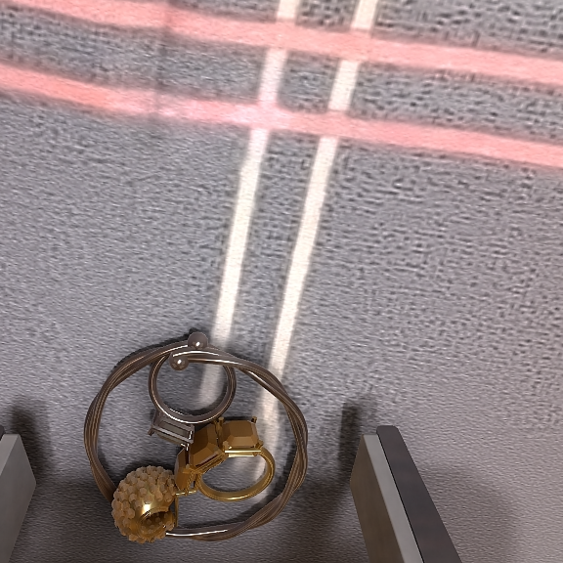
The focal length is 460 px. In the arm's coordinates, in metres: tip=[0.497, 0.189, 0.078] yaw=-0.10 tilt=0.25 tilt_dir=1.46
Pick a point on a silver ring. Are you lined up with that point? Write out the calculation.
Silver ring: pixel (181, 427)
Going straight down, the gripper lands at: (194, 422)
Error right in the image ≈ -0.002 m
Error up in the image ≈ 0.005 m
Image right, in the arm's axes = (cos(yaw), sin(yaw)) = (cos(-0.10), sin(-0.10)) = (0.995, -0.100)
Image up, in the arm's axes = (-sin(yaw), cos(yaw)) = (0.100, 0.995)
Move = error right × image right + error up × image up = -0.002 × (0.995, -0.100) + 0.005 × (0.100, 0.995) = (-0.001, 0.005) m
Target = tip + move = (0.497, 0.189) + (-0.001, 0.005) = (0.496, 0.194) m
Length of the move = √((-0.001)² + 0.005²) = 0.005 m
Lined up (within 0.02 m)? 0.005 < 0.02, so yes
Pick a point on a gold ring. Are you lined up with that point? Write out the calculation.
Gold ring: pixel (243, 432)
Going straight down, the gripper lands at: (194, 422)
Error right in the image ≈ 0.012 m
Error up in the image ≈ 0.002 m
Image right, in the arm's axes = (cos(yaw), sin(yaw)) = (cos(-0.10), sin(-0.10)) = (0.995, -0.100)
Image up, in the arm's axes = (-sin(yaw), cos(yaw)) = (0.100, 0.995)
Move = error right × image right + error up × image up = 0.012 × (0.995, -0.100) + 0.002 × (0.100, 0.995) = (0.012, 0.001) m
Target = tip + move = (0.497, 0.189) + (0.012, 0.001) = (0.509, 0.190) m
Length of the move = √(0.012² + 0.001²) = 0.012 m
Lined up (within 0.02 m)? 0.012 < 0.02, so yes
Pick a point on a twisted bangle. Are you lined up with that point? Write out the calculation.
Twisted bangle: pixel (194, 351)
Going straight down, the gripper lands at: (194, 422)
Error right in the image ≈ 0.001 m
Error up in the image ≈ 0.023 m
Image right, in the arm's axes = (cos(yaw), sin(yaw)) = (cos(-0.10), sin(-0.10)) = (0.995, -0.100)
Image up, in the arm's axes = (-sin(yaw), cos(yaw)) = (0.100, 0.995)
Move = error right × image right + error up × image up = 0.001 × (0.995, -0.100) + 0.023 × (0.100, 0.995) = (0.003, 0.023) m
Target = tip + move = (0.497, 0.189) + (0.003, 0.023) = (0.500, 0.212) m
Length of the move = √(0.003² + 0.023²) = 0.023 m
Lined up (within 0.02 m)? 0.023 ≥ 0.02, so no
